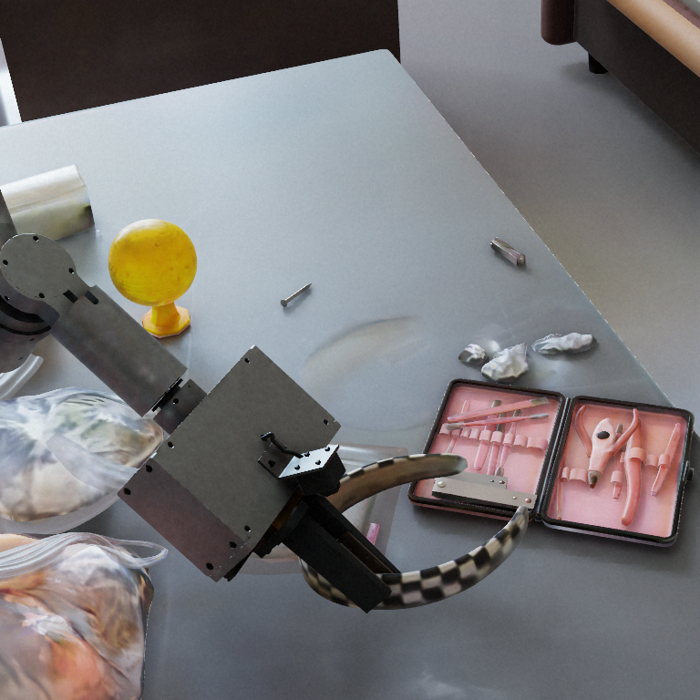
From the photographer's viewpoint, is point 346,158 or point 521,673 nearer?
point 521,673

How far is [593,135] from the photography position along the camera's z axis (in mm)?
2348

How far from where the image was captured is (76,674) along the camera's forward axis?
2.707ft

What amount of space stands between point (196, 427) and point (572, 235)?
1383 mm

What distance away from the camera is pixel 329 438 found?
0.889 m

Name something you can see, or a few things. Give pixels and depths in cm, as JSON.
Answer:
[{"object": "pink manicure case", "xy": [593, 510], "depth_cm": 100.4}, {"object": "pink cuticle nipper", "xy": [602, 439], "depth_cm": 105.5}]

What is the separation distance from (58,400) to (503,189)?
1317mm

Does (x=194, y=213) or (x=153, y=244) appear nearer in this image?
(x=153, y=244)

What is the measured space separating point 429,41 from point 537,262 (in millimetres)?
1521

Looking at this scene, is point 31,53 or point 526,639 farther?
point 31,53

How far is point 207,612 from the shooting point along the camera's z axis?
95.4cm

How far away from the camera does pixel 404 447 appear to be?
1079mm

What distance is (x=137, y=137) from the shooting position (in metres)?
1.523

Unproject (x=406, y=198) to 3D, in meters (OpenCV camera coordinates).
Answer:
(0.059, -0.160, 1.379)

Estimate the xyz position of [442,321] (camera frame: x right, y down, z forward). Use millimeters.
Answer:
(85, -26, 1209)

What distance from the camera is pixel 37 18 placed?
1.974m

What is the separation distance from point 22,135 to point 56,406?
2.002ft

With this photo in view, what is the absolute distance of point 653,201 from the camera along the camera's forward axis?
7.103 feet
